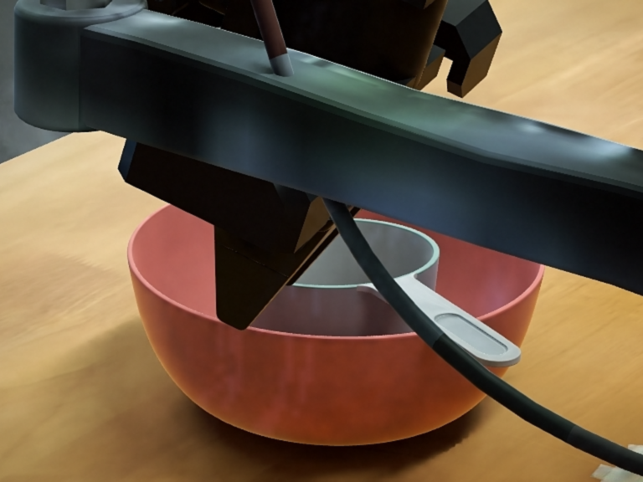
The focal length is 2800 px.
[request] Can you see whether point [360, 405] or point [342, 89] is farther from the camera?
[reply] Point [360, 405].
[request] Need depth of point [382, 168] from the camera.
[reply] 23.4 inches.
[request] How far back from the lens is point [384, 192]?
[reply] 23.5 inches.
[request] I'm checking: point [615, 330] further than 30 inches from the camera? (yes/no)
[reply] Yes.
